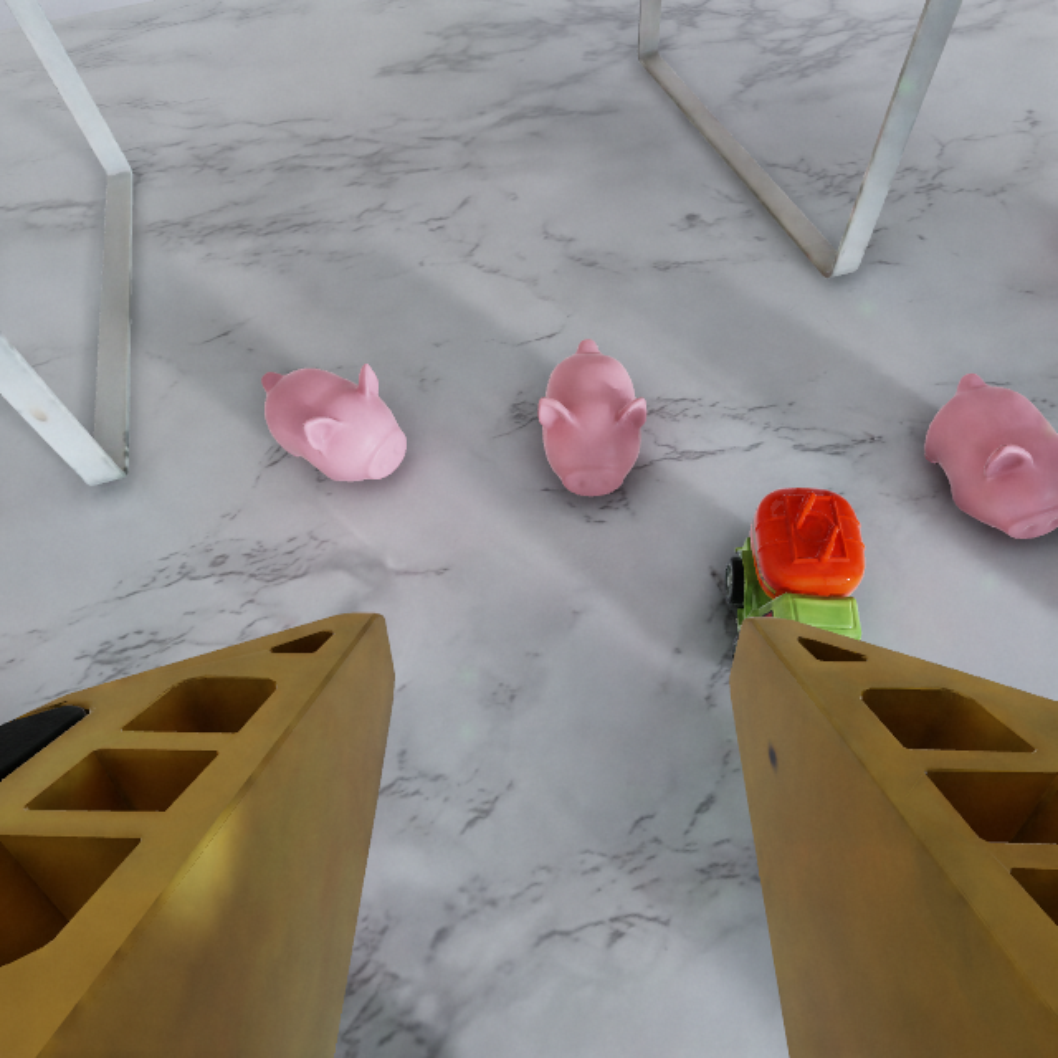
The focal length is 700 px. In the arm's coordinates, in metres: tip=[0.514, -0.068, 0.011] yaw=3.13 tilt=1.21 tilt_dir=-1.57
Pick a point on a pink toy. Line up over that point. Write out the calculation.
Pink toy: at (331, 407)
Where the gripper would land: (569, 796)
Offset right in the picture ~ -0.074 m
Offset up in the picture ~ 0.107 m
Picture right, in the arm's axes = (cos(yaw), sin(yaw)) = (cos(3.13), sin(3.13)) = (-1.000, 0.012)
Picture up, in the arm's axes = (-sin(yaw), cos(yaw)) = (-0.012, -1.000)
Move = offset right * picture right + offset up * picture up = -0.074 * (-1.000, 0.012) + 0.107 * (-0.012, -1.000) = (0.073, -0.108) m
New position = tip + move = (0.514, -0.068) + (0.073, -0.108) = (0.587, -0.176) m
Length of the move = sqrt(0.073**2 + (-0.108)**2) = 0.130 m
Already lined up (within 0.02 m)? 0.130 >= 0.02, so no
